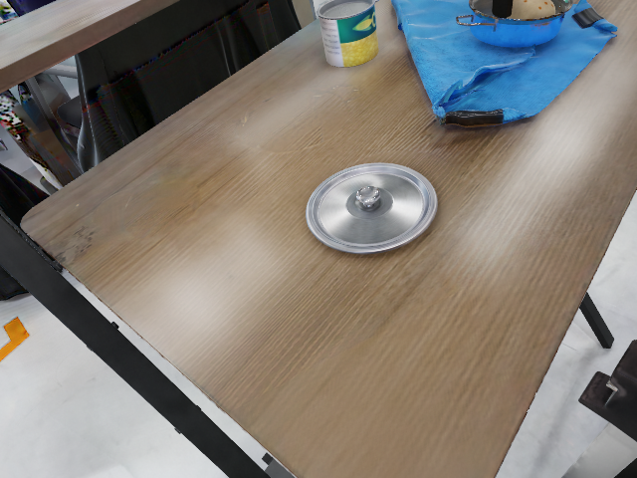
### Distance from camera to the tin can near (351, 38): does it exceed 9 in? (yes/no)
Yes

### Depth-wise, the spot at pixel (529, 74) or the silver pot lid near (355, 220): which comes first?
The silver pot lid near (355, 220)

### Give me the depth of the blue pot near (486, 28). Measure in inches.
Approx. 17.0 in

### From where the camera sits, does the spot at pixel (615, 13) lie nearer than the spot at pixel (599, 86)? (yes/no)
No

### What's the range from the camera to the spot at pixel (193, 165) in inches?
Approx. 16.3 in

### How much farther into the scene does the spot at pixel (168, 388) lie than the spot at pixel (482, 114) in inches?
Approx. 3.5 in

